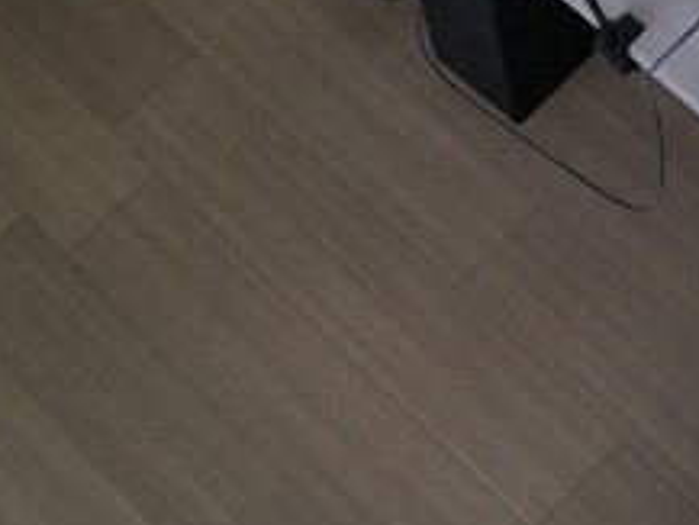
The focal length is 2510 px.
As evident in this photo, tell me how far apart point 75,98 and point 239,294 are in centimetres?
44.7

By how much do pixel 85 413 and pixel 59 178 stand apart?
398 millimetres

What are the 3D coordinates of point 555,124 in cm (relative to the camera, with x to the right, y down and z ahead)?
(31.9, -21.5, 387.6)

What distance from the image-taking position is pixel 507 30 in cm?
359.8

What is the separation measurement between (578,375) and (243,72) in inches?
29.42

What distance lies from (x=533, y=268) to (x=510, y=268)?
0.113ft

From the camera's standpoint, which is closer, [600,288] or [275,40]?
[600,288]

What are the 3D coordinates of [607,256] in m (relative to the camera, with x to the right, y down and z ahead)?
(0.389, -0.009, 3.776)

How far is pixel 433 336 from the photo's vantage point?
12.367 feet

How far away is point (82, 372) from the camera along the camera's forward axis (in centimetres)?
383.6

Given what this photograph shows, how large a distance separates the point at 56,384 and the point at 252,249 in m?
0.36

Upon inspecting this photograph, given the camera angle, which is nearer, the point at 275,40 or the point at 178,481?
the point at 178,481

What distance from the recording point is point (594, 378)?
3.70 metres

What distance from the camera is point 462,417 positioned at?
3.71 meters

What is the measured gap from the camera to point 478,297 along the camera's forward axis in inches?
148.92

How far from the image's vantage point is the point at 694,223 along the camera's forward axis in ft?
12.38

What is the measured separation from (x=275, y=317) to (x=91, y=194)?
1.210 feet

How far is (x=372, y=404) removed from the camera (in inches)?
147.34

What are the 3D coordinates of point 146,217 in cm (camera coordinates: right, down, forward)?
(-31.4, -7.0, 392.1)

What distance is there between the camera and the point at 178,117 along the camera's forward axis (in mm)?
3981
